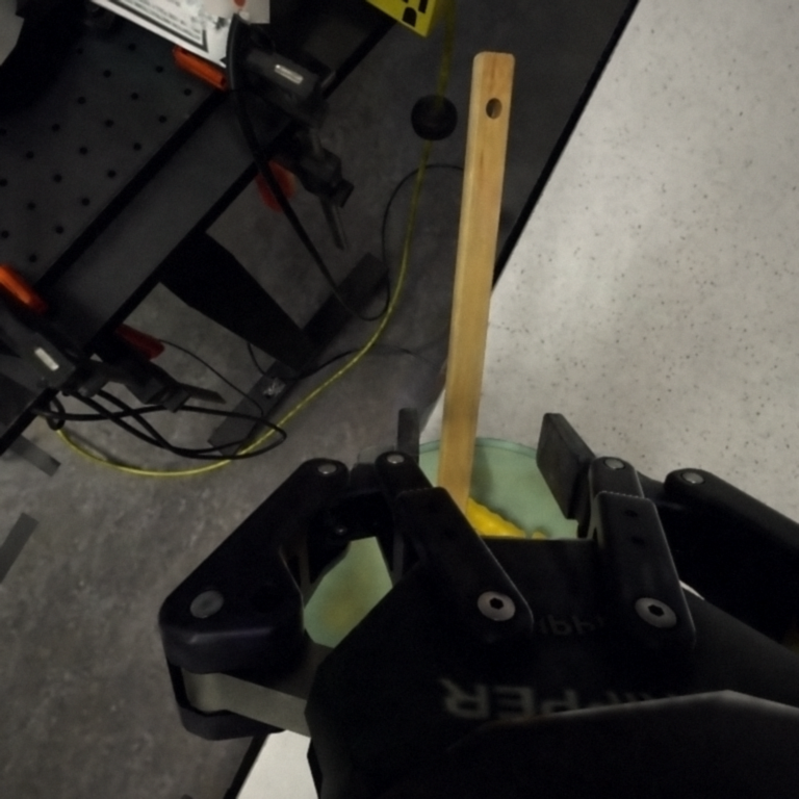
sideways move to pixel 524,386: right: 52 millimetres
pre-approach fingertip alignment for the wooden-handled utensil at 460,456: left: 2 millimetres, down: 25 millimetres
alignment offset from the tool axis to pixel 15,56: left: 297 millimetres, up: 177 millimetres
